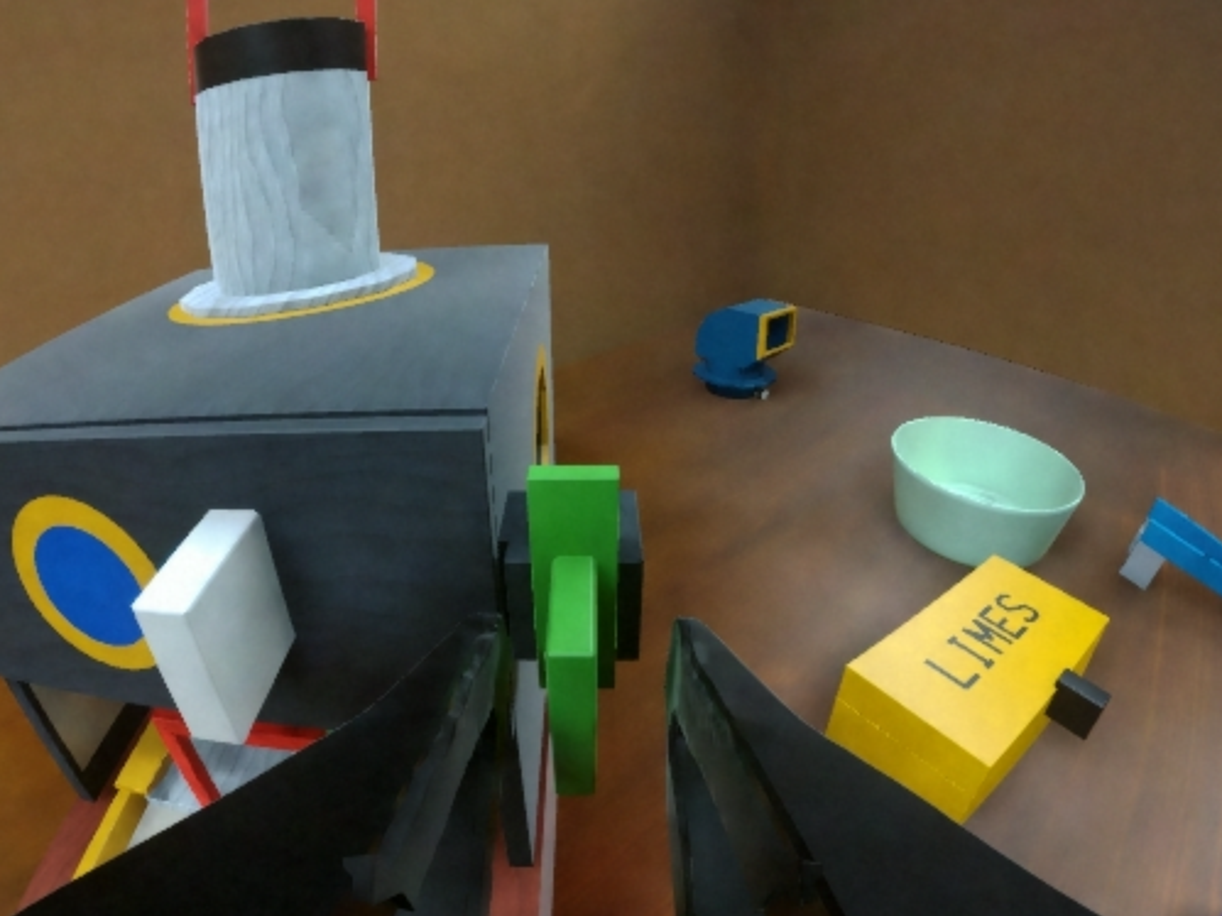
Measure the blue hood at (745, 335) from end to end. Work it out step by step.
Physical size ≈ 8.0 cm
Edge pixels: (741, 399), (748, 301)
Size in pixels = √((748 − 741)² + (399 − 301)²) = 98 px
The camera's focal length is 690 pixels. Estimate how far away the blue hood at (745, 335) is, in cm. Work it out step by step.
Depth = focal length × physical size ÷ size in pixels = 690 × 8.0 ÷ 98 = 56.3 cm
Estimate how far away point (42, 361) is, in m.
0.132
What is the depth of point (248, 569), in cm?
9.3
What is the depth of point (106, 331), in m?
0.152
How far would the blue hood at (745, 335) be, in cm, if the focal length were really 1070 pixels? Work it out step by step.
Depth = focal length × physical size ÷ size in pixels = 1070 × 8.0 ÷ 98 = 87.3 cm
